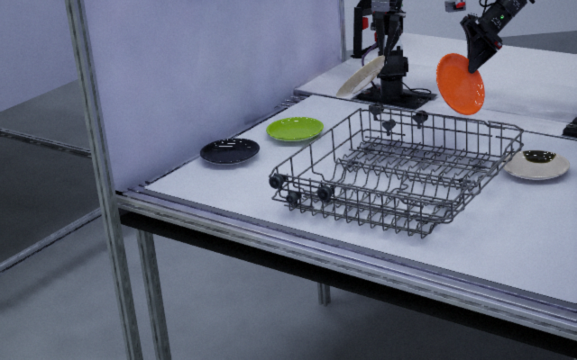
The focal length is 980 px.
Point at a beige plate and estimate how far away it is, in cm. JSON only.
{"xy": [535, 168], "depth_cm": 227.8}
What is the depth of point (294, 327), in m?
3.127
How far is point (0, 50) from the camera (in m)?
3.088
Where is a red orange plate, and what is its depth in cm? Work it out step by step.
Pixel: (467, 85)
Edges: (445, 55), (475, 113)
Span in the image = √((475 - 445)² + (113 - 55)²) = 65 px
Real span ≈ 15.1 cm
Distance = focal length · real span / span in the image = 980 · 15.1 / 65 = 227.7 cm
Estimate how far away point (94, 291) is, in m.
3.425
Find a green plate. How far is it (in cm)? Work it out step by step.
Pixel: (293, 130)
Edges: (266, 129), (322, 129)
Span in the image = 322 - 266 = 56 px
Real span ≈ 15.0 cm
Distance = focal length · real span / span in the image = 980 · 15.0 / 56 = 262.5 cm
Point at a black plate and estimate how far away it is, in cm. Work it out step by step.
Pixel: (215, 150)
Edges: (200, 154), (259, 149)
Span in the image = √((259 - 200)² + (154 - 149)²) = 59 px
Real span ≈ 15.0 cm
Distance = focal length · real span / span in the image = 980 · 15.0 / 59 = 249.2 cm
